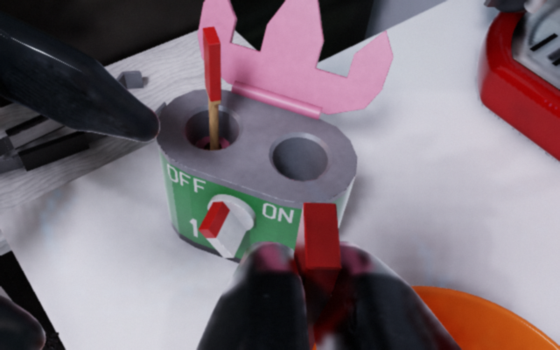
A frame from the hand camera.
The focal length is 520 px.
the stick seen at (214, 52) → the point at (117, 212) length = 0.153 m
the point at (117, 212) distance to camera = 0.338 m
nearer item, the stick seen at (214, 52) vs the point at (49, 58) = the point at (49, 58)
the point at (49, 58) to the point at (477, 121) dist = 0.337 m
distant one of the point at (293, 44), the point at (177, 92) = the point at (177, 92)
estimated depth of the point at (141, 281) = 0.311 m
